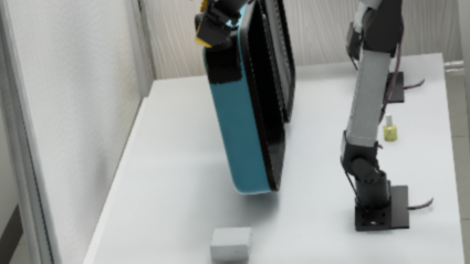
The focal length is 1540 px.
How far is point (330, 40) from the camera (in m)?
3.823
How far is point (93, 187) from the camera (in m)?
3.305
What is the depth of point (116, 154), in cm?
358.5
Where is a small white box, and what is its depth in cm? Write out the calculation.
Location: (228, 238)
Opposite edges: (210, 245), (253, 243)
Size in the image = √((253 − 210)² + (245 − 243)²) = 43 px
True size ≈ 8.6 cm
Depth = focal length × true size ÷ size in the image = 1540 × 8.6 ÷ 43 = 308.0 cm
